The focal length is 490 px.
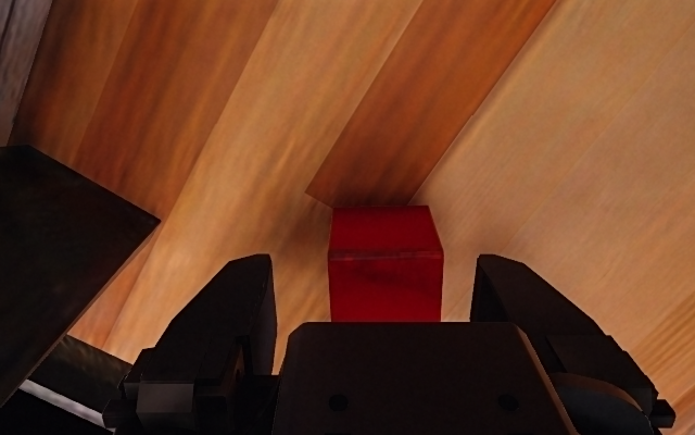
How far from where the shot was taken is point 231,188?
14.3 centimetres

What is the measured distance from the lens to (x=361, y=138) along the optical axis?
13.6 cm

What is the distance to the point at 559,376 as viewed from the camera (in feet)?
0.237

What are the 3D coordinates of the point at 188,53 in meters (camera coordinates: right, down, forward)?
(-0.042, -0.043, 0.128)

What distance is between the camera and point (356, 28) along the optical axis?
4.89 inches

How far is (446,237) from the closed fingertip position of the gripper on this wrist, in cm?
3.2

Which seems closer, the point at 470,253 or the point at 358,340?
the point at 358,340

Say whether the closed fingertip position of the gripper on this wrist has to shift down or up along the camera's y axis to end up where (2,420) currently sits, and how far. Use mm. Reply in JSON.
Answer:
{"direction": "down", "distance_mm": 102}

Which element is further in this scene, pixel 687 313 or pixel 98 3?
pixel 687 313

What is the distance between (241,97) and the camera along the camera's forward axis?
13.2 centimetres

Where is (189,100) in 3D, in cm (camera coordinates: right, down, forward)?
(-4.3, -3.2, 13.3)

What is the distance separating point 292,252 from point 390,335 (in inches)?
3.84

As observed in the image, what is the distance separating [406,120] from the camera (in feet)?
0.438

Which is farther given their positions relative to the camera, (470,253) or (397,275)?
(470,253)

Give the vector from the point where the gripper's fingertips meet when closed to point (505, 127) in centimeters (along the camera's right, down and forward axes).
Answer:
(3.6, -4.4, 0.3)

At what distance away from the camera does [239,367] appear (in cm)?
9.0

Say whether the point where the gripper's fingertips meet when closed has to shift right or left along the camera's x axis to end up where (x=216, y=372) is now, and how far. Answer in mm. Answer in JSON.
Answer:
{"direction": "left", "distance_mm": 29}

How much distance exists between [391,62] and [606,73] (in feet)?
0.185

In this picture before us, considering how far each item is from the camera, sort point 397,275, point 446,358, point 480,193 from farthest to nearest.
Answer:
1. point 480,193
2. point 397,275
3. point 446,358

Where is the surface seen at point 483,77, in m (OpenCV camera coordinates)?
(0.036, -0.037, 0.128)

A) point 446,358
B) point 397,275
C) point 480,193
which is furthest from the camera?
point 480,193

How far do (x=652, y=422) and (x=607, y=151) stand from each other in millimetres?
76

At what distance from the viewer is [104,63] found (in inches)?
5.09

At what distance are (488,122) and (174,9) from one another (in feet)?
0.286

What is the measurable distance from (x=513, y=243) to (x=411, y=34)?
0.069m

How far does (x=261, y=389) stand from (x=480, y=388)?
5.4 centimetres

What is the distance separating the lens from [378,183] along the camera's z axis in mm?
141
